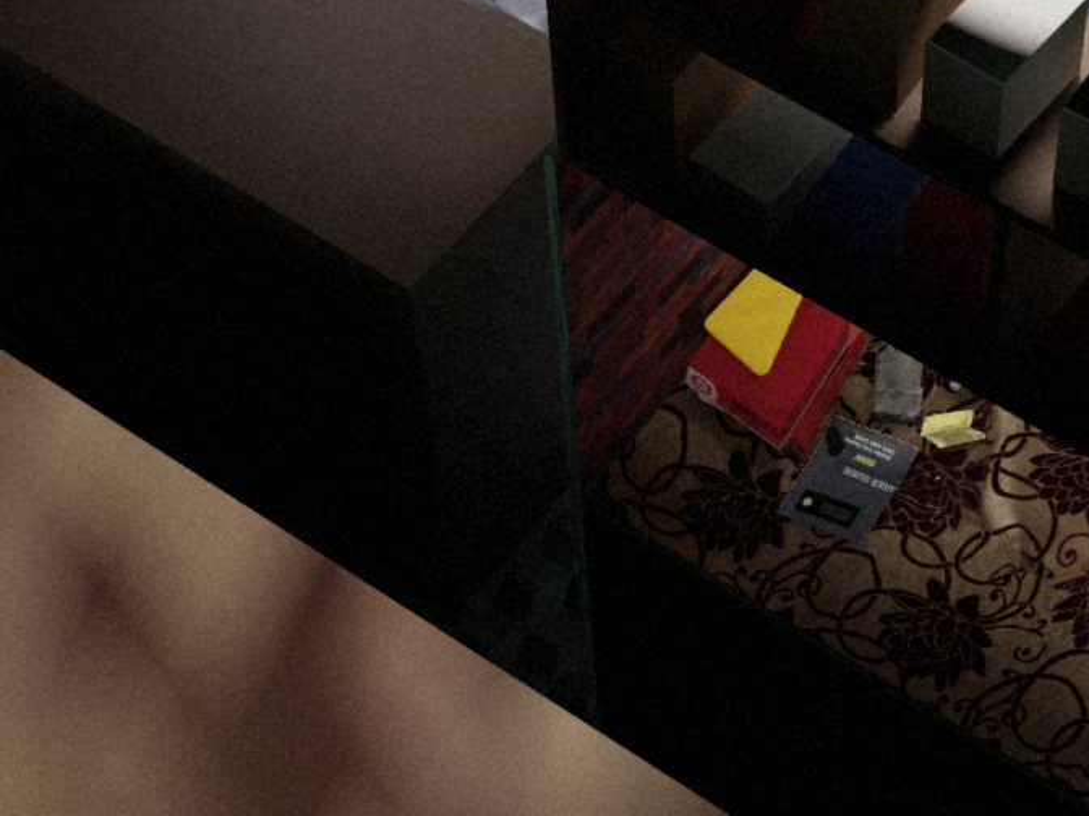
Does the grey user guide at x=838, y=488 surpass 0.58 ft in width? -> No.
